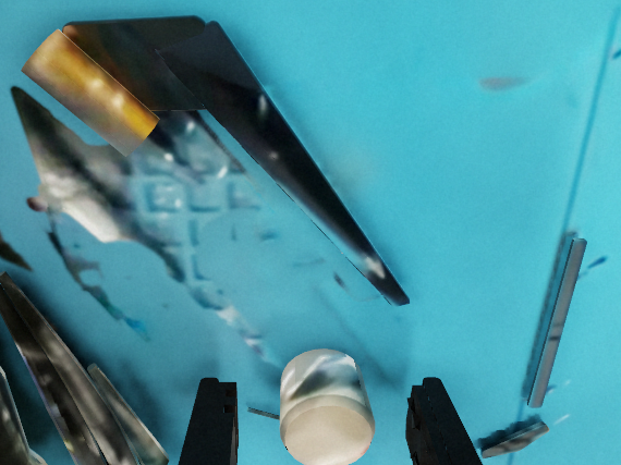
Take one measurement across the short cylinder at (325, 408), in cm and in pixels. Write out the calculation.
Actual span ≈ 1.8 cm
Edge pixels: (280, 408), (371, 408)
Span in pixels = 371 − 280 = 91 px
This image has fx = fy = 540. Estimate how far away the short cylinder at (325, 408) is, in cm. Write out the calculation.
Distance = focal length × actual span / span in pixels = 540 × 1.8 / 91 = 10.7 cm
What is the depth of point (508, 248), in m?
0.107
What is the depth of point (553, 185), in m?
0.101
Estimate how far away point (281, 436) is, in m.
0.107
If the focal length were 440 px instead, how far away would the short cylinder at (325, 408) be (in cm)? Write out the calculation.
Distance = focal length × actual span / span in pixels = 440 × 1.8 / 91 = 8.7 cm
